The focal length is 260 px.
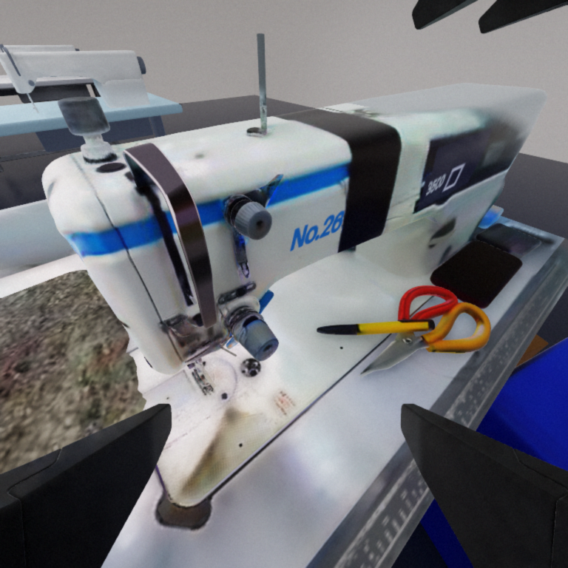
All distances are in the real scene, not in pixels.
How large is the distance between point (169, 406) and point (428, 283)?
40.5 cm

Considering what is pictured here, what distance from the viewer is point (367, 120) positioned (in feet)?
0.674

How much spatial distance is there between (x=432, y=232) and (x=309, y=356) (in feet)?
0.737

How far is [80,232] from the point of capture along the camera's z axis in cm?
10.5

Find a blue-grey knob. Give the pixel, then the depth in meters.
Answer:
(258, 344), 0.164 meters

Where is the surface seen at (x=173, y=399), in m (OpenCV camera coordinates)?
(-0.115, 0.120, 0.270)

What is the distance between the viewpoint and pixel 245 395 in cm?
27.4

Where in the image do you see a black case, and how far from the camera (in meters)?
[489, 264], 0.411 meters

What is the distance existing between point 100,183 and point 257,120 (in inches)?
5.42

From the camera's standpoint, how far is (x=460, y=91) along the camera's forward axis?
326mm

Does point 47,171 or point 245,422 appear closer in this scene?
point 47,171

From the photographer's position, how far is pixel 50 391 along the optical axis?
27.2cm

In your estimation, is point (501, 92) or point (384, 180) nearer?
point (384, 180)

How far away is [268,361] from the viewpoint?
0.302 m

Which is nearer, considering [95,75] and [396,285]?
[396,285]

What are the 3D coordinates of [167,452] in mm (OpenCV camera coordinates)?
(-105, 153, 235)

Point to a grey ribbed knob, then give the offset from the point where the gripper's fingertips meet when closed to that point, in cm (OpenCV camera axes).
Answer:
(261, 221), offset (-1.1, -8.0, 2.5)

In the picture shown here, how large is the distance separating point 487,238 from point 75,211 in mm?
588

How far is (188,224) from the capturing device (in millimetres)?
98

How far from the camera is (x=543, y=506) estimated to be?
0.048 metres
